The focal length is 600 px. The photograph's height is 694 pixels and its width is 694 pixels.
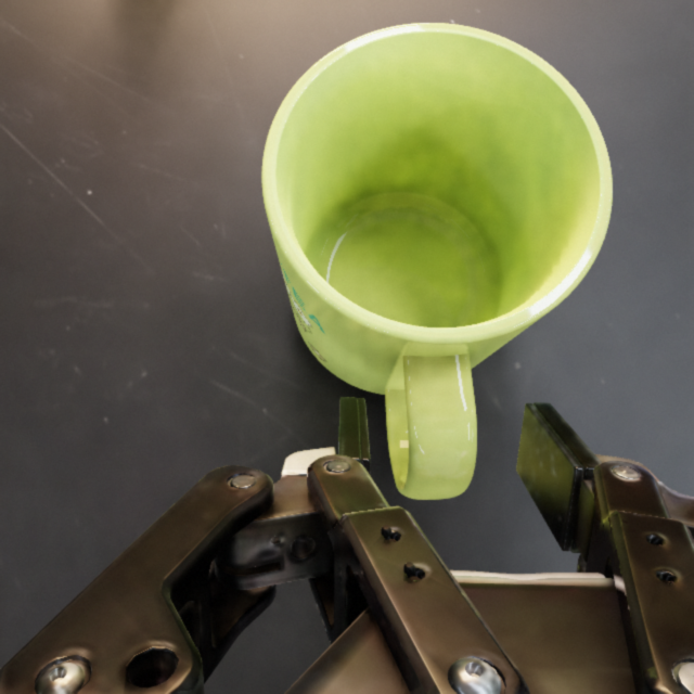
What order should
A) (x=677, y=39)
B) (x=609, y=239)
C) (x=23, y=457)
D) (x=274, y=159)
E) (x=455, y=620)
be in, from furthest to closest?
(x=677, y=39)
(x=609, y=239)
(x=23, y=457)
(x=274, y=159)
(x=455, y=620)

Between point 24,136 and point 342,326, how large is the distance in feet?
0.613

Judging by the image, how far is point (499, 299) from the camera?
0.221 meters

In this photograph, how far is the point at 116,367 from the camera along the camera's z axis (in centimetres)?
23.1

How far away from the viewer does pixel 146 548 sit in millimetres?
94

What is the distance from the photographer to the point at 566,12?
27.3 centimetres

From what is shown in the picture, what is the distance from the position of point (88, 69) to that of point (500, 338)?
0.221 m

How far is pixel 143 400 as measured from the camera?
22.9 centimetres

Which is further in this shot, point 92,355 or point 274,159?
point 92,355

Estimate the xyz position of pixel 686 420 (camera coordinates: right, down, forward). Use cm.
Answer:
(13.1, 2.8, 23.3)

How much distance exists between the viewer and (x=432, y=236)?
0.236m

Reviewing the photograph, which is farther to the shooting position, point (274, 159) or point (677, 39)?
point (677, 39)

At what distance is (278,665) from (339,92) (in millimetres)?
187

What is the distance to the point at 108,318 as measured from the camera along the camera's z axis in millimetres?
236

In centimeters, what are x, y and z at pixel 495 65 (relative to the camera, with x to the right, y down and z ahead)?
(3.9, -7.5, 16.1)

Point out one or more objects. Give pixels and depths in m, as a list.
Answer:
- mug (498, 197): 0.206 m

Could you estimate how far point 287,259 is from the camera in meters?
0.142

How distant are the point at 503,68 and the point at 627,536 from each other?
0.123 m
